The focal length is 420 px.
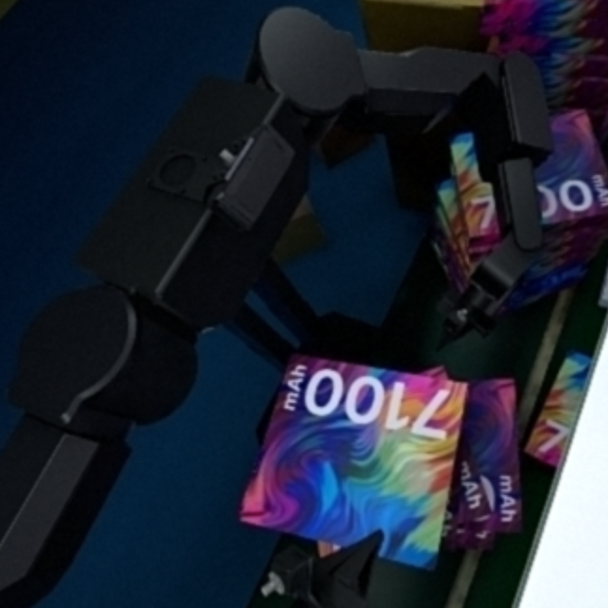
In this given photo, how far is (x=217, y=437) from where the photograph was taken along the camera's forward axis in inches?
74.19

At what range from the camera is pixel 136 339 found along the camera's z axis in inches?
16.83

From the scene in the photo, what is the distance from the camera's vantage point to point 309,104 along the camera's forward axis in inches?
21.06

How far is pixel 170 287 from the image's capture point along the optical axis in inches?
17.46

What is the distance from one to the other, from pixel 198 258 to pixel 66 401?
173mm

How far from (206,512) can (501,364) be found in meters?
1.407

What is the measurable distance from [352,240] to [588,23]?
1385 millimetres

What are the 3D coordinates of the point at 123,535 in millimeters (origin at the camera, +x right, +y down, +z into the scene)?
(-709, 994, 1828)

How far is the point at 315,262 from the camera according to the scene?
7.008 ft

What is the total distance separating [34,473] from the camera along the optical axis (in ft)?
1.351

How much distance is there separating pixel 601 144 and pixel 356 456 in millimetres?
1100

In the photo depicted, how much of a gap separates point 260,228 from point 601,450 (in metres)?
0.456

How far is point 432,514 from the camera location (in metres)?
0.503

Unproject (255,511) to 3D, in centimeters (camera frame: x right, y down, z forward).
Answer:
(-6.0, 30.6, 59.5)

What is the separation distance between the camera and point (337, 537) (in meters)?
0.535

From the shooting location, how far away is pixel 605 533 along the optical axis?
0.330 m

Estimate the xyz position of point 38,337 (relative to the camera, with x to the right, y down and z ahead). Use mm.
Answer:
(-233, 42, 459)

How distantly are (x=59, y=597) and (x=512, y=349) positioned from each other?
203.7 cm
